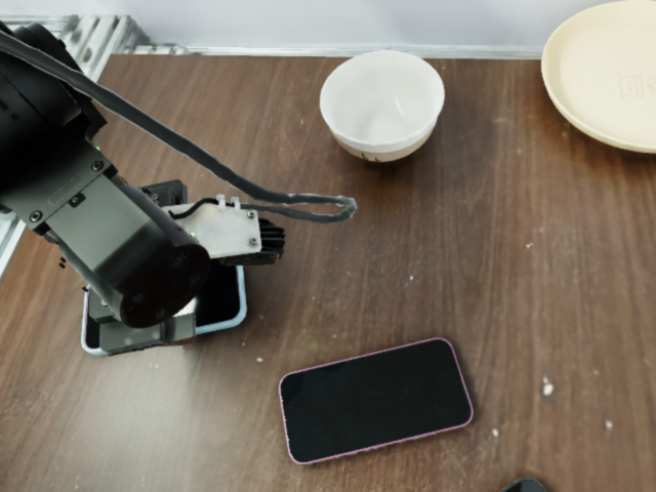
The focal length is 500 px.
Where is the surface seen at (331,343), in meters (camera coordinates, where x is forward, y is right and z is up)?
(0.430, 0.003, -0.085)

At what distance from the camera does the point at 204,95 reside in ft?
1.936

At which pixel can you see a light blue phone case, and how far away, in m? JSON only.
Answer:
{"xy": [237, 319], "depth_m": 0.439}

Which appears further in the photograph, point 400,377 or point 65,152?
point 400,377

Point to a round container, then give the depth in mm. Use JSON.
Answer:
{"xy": [370, 105], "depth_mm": 527}

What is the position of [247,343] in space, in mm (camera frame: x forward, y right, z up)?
(441, -71, -87)

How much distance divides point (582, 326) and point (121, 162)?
495 millimetres

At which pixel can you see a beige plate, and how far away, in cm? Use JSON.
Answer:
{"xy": [655, 86], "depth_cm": 49.9}

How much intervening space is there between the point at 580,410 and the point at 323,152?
13.25 inches

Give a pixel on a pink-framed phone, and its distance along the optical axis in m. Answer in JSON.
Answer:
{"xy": [435, 387], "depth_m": 0.392}

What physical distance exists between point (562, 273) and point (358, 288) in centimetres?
17.9

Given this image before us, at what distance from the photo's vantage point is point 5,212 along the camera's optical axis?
1.743 feet

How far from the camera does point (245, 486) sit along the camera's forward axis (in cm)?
38.8

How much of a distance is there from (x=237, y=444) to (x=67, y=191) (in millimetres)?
249

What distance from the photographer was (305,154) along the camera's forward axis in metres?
0.529

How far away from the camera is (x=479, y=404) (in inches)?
15.38

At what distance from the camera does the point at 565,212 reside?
456mm

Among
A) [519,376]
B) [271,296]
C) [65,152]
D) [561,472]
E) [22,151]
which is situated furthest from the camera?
[271,296]

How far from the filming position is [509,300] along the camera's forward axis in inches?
16.74

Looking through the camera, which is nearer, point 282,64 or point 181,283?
point 181,283

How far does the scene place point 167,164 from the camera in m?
0.549
